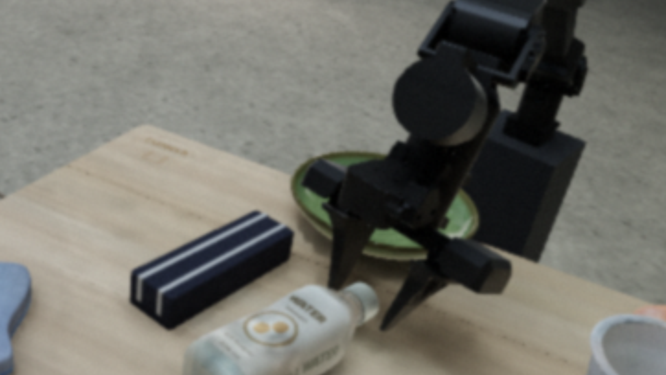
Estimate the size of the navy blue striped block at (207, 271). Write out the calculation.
Physical size ≈ 16.3 cm
Edge pixels: (136, 307), (292, 229)
Size in pixels = √((292 - 136)² + (307 - 229)²) = 174 px
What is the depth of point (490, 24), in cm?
54.4
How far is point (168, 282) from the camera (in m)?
0.58
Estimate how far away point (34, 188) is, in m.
0.73
